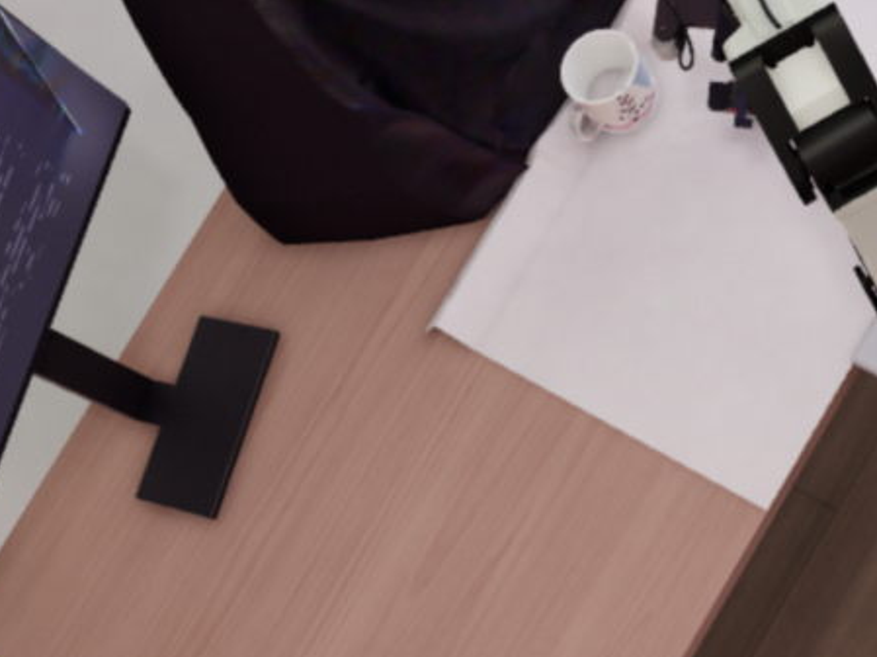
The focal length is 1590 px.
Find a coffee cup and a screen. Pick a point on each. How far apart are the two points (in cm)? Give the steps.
Coffee cup: pixel (641, 100), depth ≈ 164.3 cm
Screen: pixel (16, 169), depth ≈ 155.6 cm
Gap in the image plane ≈ 62.0 cm
Depth gap = 164.3 - 155.6 = 8.7 cm
Distance = √(gap in the image plane² + depth gap²) = √(62.0² + 8.7²) = 62.6 cm
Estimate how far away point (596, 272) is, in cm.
164.7
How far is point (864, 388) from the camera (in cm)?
229.2
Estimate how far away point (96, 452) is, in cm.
182.1
